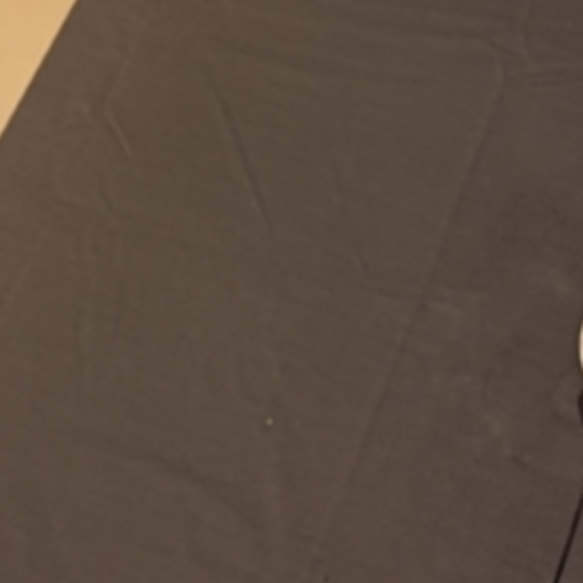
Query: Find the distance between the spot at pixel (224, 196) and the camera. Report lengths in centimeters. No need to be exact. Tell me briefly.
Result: Depth: 133 cm.
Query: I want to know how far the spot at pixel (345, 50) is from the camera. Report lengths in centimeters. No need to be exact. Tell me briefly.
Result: About 137 cm from the camera.
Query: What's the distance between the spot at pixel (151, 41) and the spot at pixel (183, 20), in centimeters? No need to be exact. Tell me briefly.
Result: Around 4 cm.
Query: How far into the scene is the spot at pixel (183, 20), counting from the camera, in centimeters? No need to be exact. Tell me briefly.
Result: Close to 144 cm.
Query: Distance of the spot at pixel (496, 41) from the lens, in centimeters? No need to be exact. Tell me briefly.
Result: Looks like 134 cm.
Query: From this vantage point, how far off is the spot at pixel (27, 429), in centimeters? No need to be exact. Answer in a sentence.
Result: It's roughly 126 cm from the lens.
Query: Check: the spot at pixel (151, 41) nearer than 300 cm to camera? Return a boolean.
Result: true
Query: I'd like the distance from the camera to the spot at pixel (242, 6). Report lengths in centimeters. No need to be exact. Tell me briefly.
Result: Looks like 143 cm.
